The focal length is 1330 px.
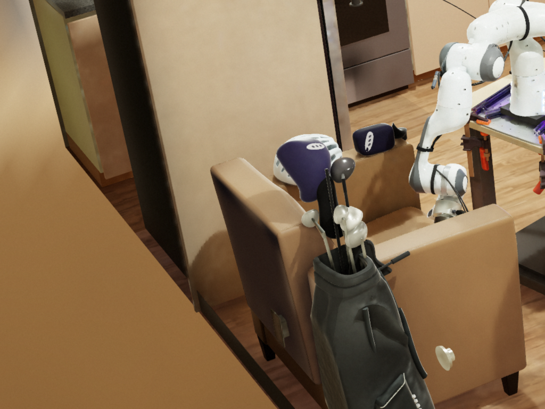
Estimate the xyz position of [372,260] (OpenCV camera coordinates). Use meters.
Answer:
(0.297, 0.165, 3.949)

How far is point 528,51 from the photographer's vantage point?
175.22 inches

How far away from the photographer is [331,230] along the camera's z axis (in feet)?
12.922

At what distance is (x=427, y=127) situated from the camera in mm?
4256

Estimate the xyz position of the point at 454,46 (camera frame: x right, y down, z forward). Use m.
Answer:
(0.582, -0.507, 4.256)

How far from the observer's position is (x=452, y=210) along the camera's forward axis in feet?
14.232

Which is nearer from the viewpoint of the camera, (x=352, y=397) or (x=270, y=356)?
(x=352, y=397)

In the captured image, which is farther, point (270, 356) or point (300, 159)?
point (270, 356)

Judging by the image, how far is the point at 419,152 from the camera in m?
4.292

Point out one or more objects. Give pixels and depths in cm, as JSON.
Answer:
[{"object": "dark grey ellipsoid", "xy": [346, 170], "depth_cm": 393.4}, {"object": "golf club cover", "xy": [386, 136], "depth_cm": 465.4}, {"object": "thin black rod", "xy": [331, 192], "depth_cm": 388.9}]

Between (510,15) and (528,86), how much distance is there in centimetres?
30.8

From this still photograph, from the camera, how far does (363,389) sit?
3.910 metres

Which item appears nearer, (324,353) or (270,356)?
(324,353)

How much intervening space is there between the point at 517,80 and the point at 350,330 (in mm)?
1185

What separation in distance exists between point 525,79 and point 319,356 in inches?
48.34

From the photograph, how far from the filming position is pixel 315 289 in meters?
3.930

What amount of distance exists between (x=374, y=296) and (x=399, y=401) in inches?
12.92

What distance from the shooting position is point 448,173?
14.040 feet
